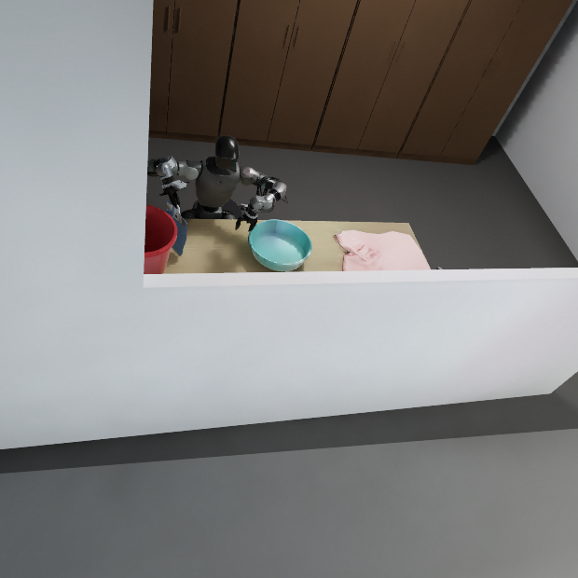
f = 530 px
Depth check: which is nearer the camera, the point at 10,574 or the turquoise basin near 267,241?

The point at 10,574 is closer to the camera.

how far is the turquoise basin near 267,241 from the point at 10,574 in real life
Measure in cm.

About 193 cm.

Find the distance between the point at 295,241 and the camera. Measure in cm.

The point at 295,241 sits about 294 cm away.

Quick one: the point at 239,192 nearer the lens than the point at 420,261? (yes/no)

no

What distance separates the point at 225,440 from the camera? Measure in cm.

292 cm or so.

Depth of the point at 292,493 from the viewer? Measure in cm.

Approximately 282 cm.

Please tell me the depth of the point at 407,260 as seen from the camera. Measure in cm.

It's roughly 306 cm from the lens.

